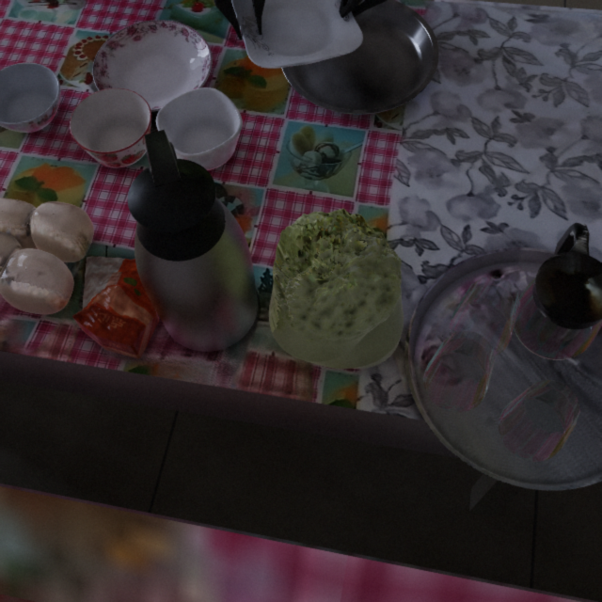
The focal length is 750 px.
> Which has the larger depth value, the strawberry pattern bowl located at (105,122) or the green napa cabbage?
the strawberry pattern bowl
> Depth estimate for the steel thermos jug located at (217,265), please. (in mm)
about 787 millimetres
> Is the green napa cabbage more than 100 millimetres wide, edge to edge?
yes
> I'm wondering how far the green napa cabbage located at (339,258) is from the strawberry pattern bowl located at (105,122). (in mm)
about 520 millimetres
